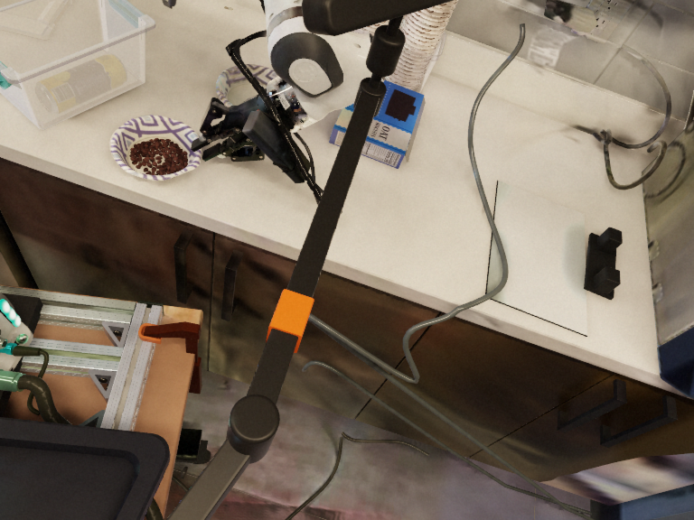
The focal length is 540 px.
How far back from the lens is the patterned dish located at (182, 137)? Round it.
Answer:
The distance between the lens and the patterned dish located at (182, 137) is 98cm.
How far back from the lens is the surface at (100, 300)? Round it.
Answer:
The distance between the lens and the surface at (100, 300) is 83cm.
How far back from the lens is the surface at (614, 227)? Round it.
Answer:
The distance between the lens and the surface at (614, 227) is 113cm.
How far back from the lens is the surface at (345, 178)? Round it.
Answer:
The distance between the lens and the surface at (345, 178) is 45cm.
